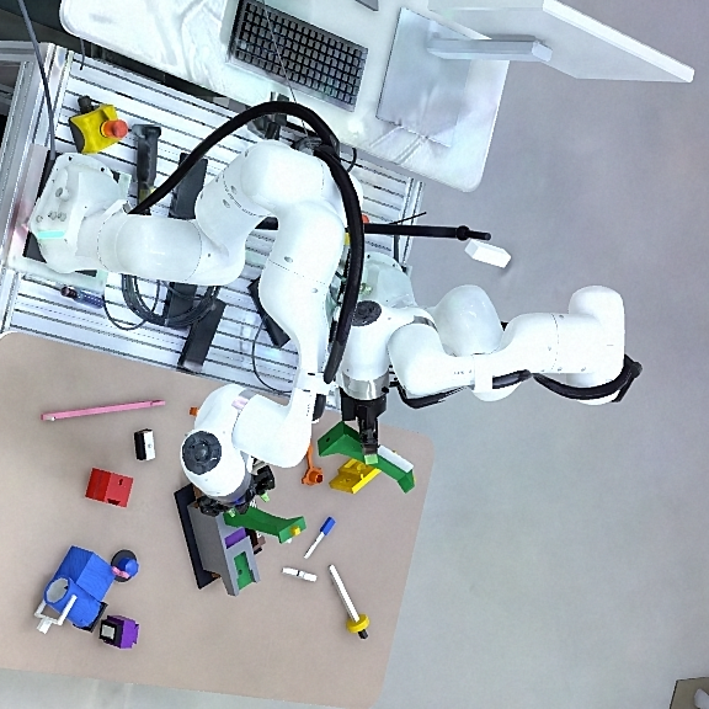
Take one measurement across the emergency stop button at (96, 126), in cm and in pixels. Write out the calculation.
Actual size ~ 10.6 cm
Edges: (81, 96), (106, 147)
Apparent size = sqrt((106 - 81)**2 + (147 - 96)**2) = 57 px
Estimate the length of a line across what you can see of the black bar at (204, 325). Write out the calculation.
Actual size ~ 14.6 cm
Edges: (188, 369), (214, 301)
Apparent size = sqrt((214 - 188)**2 + (369 - 301)**2) = 73 px
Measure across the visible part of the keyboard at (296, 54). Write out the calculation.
Actual size ~ 13.9 cm
Edges: (284, 86), (309, 23)
Apparent size = sqrt((309 - 284)**2 + (86 - 23)**2) = 68 px
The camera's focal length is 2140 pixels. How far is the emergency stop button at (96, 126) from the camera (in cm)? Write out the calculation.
Depth = focal length * actual size / apparent size = 2140 * 10.6 / 57 = 398.0 cm
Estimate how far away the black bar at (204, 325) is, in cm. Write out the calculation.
Depth = focal length * actual size / apparent size = 2140 * 14.6 / 73 = 428.0 cm
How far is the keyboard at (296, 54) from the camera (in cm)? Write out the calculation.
Depth = focal length * actual size / apparent size = 2140 * 13.9 / 68 = 437.4 cm
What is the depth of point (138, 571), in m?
4.074
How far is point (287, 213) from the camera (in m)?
3.456
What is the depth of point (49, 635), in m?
3.949
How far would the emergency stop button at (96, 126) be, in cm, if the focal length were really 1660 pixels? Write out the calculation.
Depth = focal length * actual size / apparent size = 1660 * 10.6 / 57 = 308.7 cm
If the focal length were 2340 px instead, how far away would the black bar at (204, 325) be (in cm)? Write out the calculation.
Depth = focal length * actual size / apparent size = 2340 * 14.6 / 73 = 468.0 cm
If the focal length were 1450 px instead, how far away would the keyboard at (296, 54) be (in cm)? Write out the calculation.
Depth = focal length * actual size / apparent size = 1450 * 13.9 / 68 = 296.4 cm
